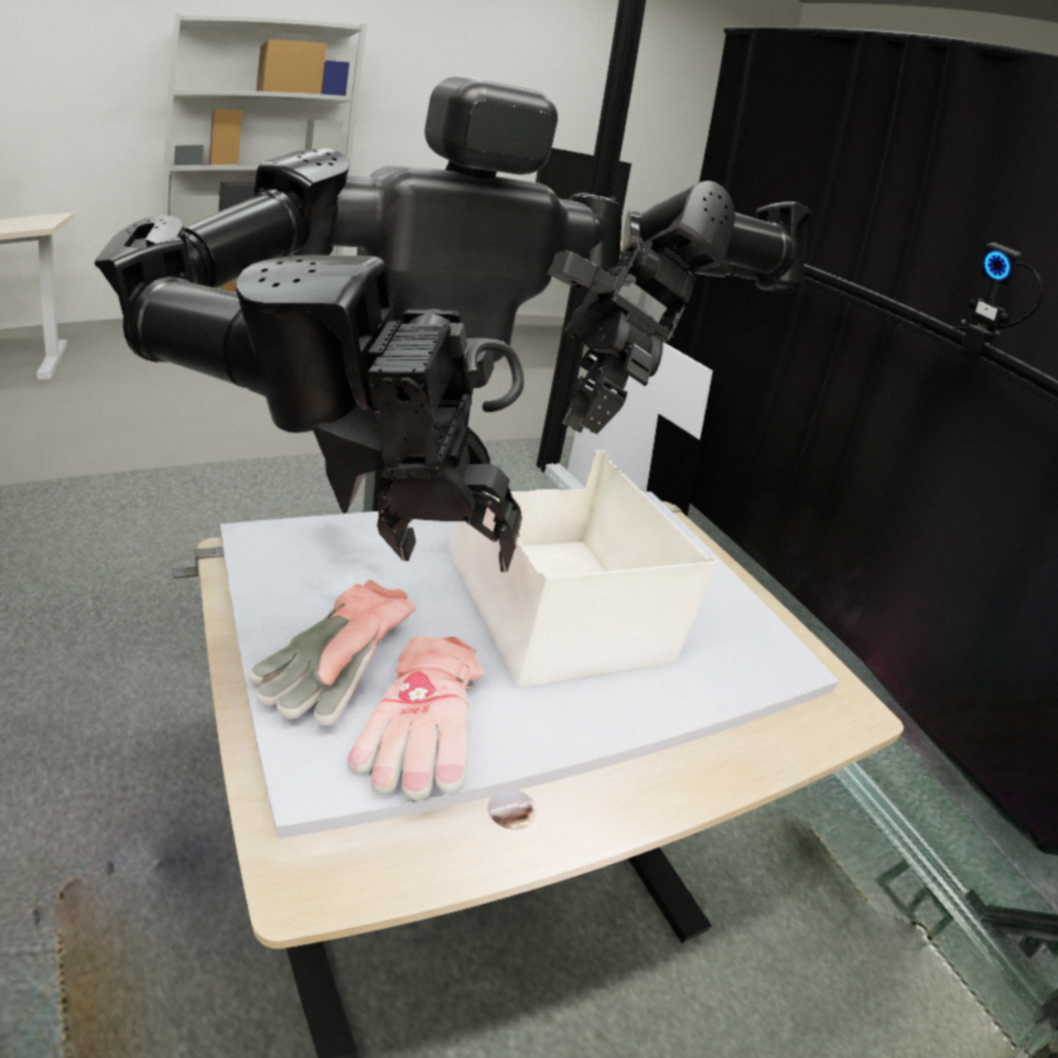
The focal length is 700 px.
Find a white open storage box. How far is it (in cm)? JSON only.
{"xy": [551, 611], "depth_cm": 67.8}
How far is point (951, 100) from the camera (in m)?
1.041
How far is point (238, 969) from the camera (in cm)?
94.6
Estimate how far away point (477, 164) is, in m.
0.793
